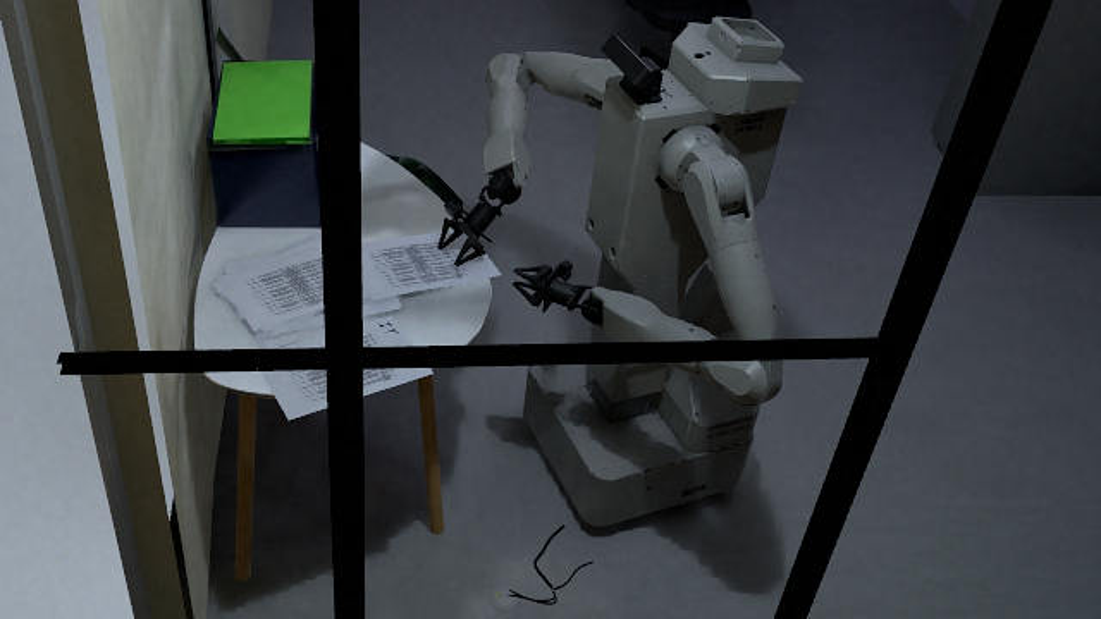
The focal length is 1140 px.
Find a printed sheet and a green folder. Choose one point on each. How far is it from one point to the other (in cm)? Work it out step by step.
Printed sheet: at (274, 286), depth ~ 263.9 cm
Green folder: at (253, 100), depth ~ 276.1 cm
Offset across the image ~ 45.9 cm
Depth offset = 276.1 - 263.9 = 12.2 cm
Total distance = sqrt(offset across the image**2 + depth offset**2) = sqrt(45.9**2 + 12.2**2) = 47.5 cm
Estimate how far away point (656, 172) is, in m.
2.565
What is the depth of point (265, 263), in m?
2.700
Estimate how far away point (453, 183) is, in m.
4.379
